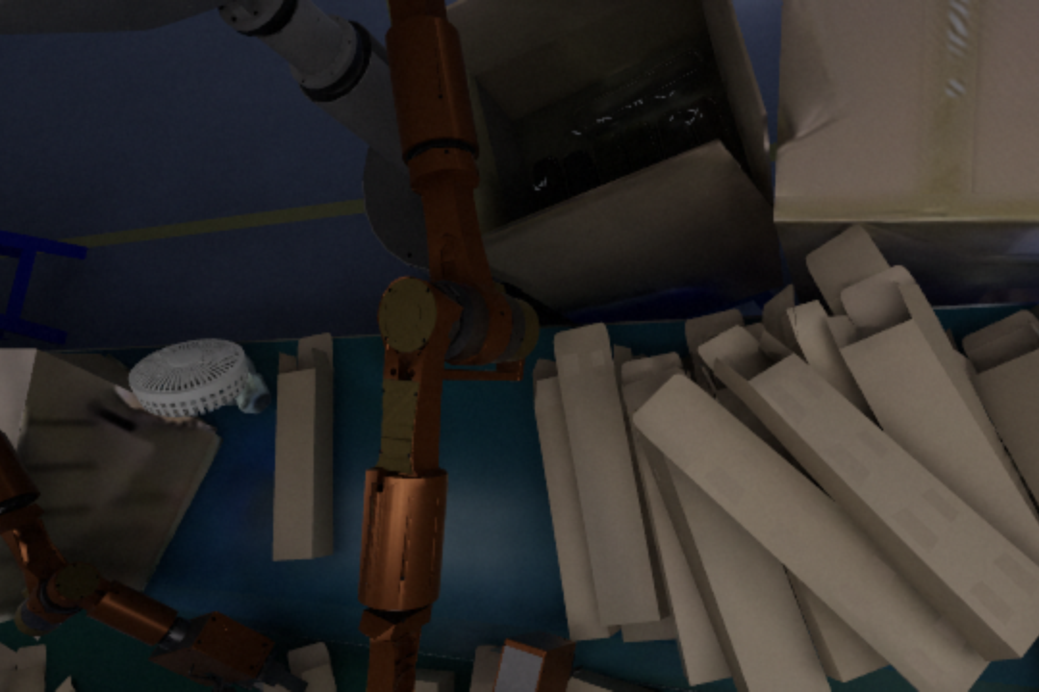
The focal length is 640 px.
Estimate how far from the lens the piled carton sleeve located at <918, 535> is.
[A] 46.6 centimetres [B] 11.7 centimetres [C] 5.8 centimetres [D] 23.3 centimetres
[A] 46.6 centimetres
The piled carton sleeve located at <918, 535>: how wide?
[A] 3.7 centimetres [B] 6.8 centimetres
[B] 6.8 centimetres
